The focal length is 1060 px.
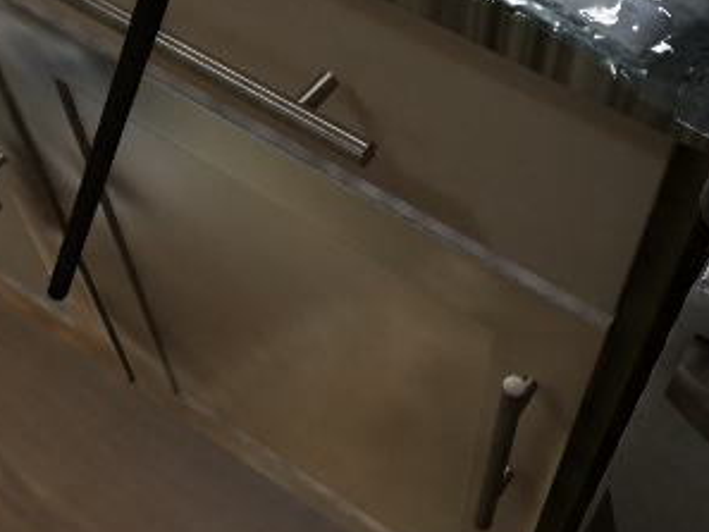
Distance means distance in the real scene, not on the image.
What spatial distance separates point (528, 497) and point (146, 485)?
58.7cm

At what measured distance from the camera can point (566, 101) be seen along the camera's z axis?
386 mm

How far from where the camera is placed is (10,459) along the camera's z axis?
1.180m

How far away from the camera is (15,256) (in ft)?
3.405

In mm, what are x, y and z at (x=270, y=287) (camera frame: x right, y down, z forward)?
(-55, 14, 709)

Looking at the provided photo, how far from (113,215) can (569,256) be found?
0.425 metres

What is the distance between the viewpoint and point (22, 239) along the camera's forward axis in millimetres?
981

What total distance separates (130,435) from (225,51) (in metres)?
0.766

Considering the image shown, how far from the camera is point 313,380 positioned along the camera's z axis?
2.593 feet

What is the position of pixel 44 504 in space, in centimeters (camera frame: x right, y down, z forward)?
(-32.9, 25.3, 115.1)

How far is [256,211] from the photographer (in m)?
0.635

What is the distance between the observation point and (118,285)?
87.9 cm

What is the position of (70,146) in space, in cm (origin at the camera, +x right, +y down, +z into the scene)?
(-19.0, -8.0, 71.8)

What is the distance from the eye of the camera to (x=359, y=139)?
0.435 meters

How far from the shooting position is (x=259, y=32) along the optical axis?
18.76 inches
